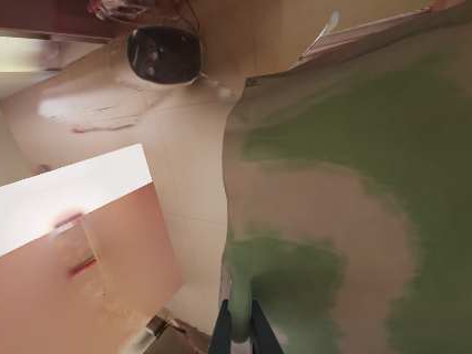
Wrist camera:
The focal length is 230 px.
Question: How wide does the black appliance measure? Measure in millimetres.
Answer: 364

Question: What's the distance to the black appliance from the camera position? Measure in millimetres.
Answer: 982

